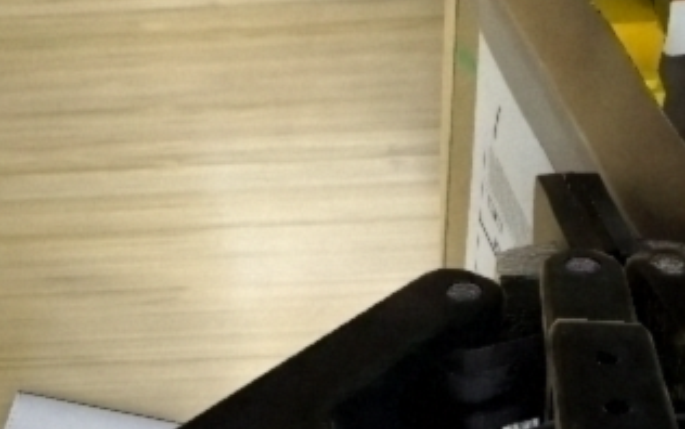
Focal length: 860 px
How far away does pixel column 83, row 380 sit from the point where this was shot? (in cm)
That's 64.1 centimetres.
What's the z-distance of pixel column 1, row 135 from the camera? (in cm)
46.9 centimetres.
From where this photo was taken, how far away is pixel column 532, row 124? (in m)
It's 0.218 metres away.
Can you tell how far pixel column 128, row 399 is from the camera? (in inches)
Somewhere near 25.9 inches.
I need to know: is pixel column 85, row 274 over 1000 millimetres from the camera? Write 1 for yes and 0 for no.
0
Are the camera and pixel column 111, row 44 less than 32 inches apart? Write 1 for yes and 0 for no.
1
